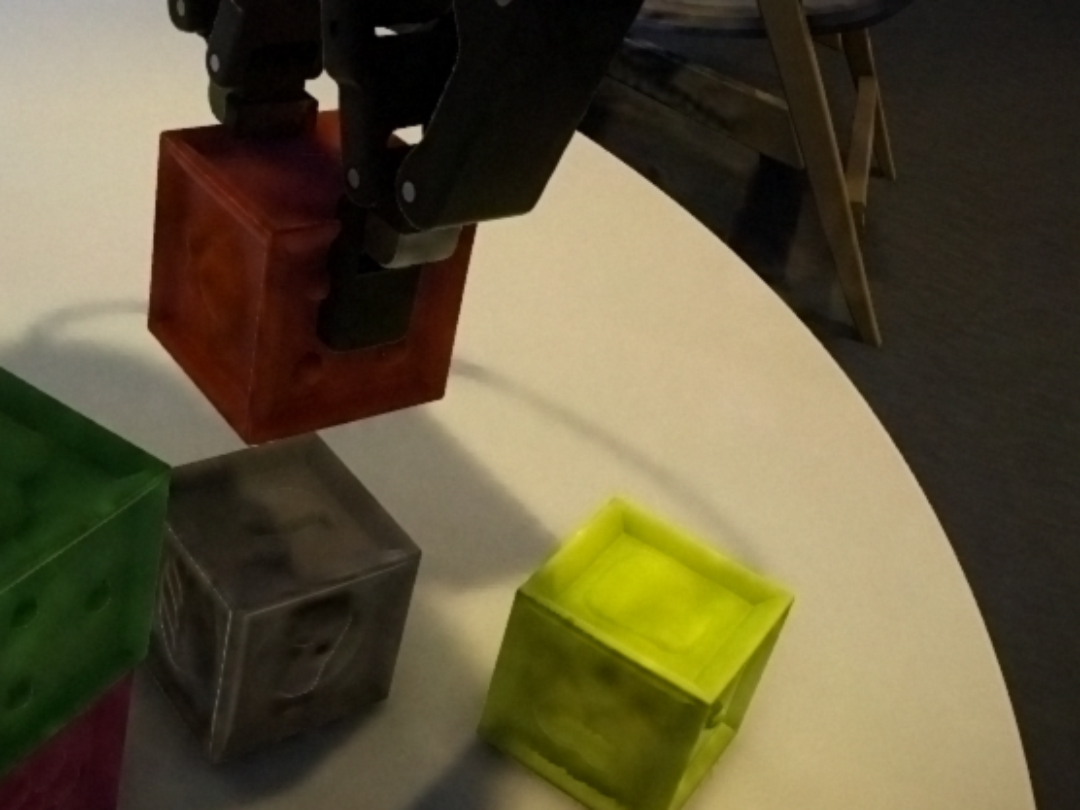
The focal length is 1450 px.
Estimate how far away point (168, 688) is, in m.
0.379
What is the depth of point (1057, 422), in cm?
203.3
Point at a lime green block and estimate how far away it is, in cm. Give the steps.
Pixel: (591, 649)
Opposite edges: (556, 788), (694, 540)
Size in the image = √((694 - 556)² + (788 - 540)²) = 284 px
Real size ≈ 7.4 cm
Depth = focal length · real size / size in the image = 1450 · 7.4 / 284 = 37.8 cm
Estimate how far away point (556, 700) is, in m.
0.366
